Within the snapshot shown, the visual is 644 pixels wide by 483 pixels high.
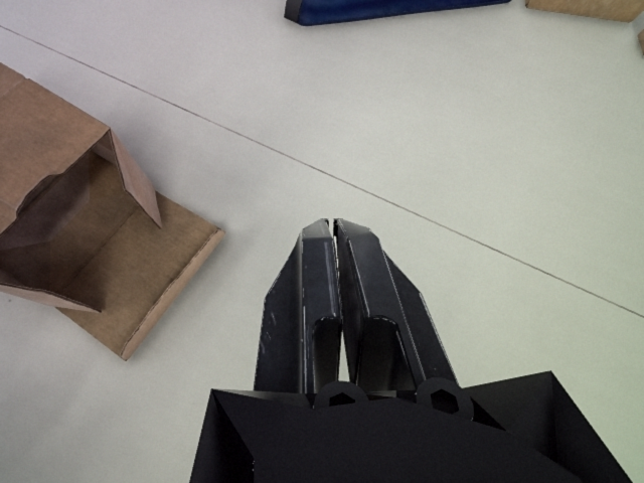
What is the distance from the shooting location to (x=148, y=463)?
20.0 centimetres

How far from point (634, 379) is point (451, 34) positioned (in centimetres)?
31.0

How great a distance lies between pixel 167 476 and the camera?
0.198m

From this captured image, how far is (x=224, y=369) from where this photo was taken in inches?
8.59

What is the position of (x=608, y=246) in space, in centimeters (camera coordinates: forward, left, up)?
(25.7, -21.1, -0.3)

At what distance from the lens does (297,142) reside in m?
0.278

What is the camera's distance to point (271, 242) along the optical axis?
248 mm

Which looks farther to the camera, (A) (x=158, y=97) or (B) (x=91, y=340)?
(A) (x=158, y=97)

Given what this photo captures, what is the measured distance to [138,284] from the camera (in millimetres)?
231

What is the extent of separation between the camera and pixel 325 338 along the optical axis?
6.4 centimetres

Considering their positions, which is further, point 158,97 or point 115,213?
point 158,97

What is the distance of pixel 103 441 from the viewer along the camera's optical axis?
203 millimetres

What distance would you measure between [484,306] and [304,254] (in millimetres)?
202

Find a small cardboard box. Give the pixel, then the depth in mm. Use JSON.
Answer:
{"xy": [55, 169], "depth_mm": 184}

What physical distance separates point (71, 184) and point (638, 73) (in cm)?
48.6

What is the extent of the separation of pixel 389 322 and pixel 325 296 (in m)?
0.013

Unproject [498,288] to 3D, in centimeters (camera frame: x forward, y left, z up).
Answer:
(24.3, -12.3, -3.3)

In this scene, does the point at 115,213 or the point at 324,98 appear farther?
the point at 324,98
